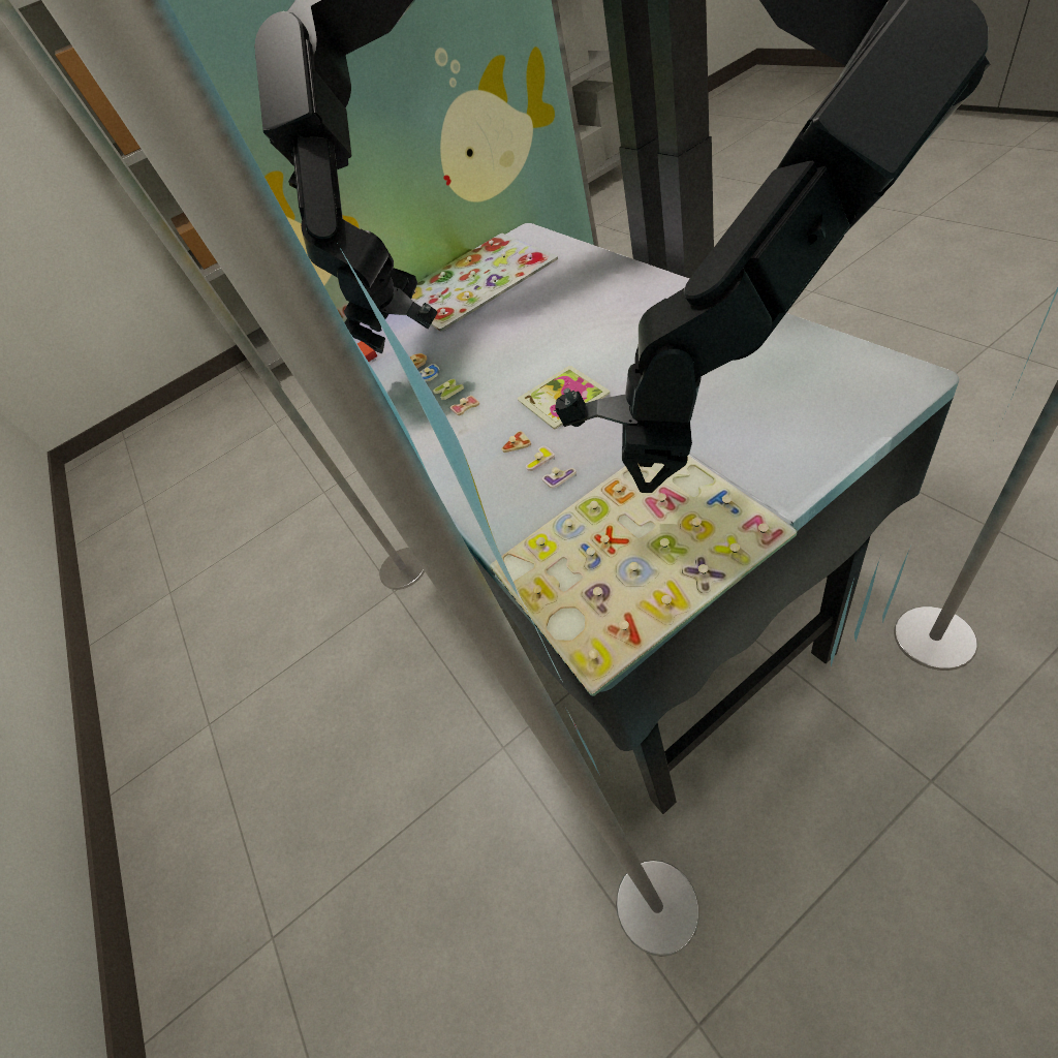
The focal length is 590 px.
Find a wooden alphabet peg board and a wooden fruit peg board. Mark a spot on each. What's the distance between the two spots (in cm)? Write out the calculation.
Wooden alphabet peg board: at (561, 615), depth ≈ 65.9 cm
Wooden fruit peg board: at (456, 288), depth ≈ 121.6 cm
Offset across the image ≈ 61.9 cm
Depth offset = 121.6 - 65.9 = 55.7 cm
Straight-line distance = sqrt(offset across the image^2 + depth offset^2) = sqrt(61.9^2 + 55.7^2) = 83.3 cm
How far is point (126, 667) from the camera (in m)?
1.819
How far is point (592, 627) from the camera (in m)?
0.636
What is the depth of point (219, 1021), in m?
1.154
